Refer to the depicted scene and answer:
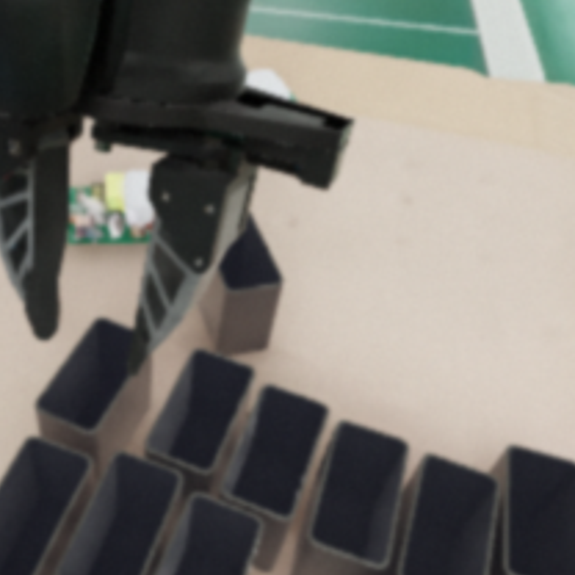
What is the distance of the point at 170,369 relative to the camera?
35.9 centimetres

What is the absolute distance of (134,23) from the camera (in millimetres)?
195

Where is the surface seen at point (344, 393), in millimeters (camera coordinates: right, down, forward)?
(25, 52, 367)

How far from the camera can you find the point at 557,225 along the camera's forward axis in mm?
481

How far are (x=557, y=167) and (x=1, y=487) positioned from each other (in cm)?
41.3

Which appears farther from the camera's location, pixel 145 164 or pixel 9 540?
pixel 145 164

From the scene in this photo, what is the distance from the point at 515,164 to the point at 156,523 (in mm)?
345

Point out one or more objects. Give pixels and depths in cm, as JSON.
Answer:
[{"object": "cardboard sheet", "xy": [388, 95], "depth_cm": 56.1}]

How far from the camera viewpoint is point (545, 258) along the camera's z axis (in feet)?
1.503

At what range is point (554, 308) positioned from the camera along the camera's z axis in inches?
16.97

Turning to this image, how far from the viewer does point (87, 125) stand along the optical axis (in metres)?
0.484

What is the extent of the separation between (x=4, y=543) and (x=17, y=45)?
0.656ft

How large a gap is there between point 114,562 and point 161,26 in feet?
0.675

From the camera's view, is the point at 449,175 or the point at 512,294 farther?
the point at 449,175

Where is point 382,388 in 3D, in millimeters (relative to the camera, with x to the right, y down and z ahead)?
(44, 50, 374)

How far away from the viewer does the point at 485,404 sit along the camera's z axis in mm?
378

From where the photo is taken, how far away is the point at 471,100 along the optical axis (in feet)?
1.869

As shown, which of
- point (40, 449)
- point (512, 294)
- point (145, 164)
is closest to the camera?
point (40, 449)
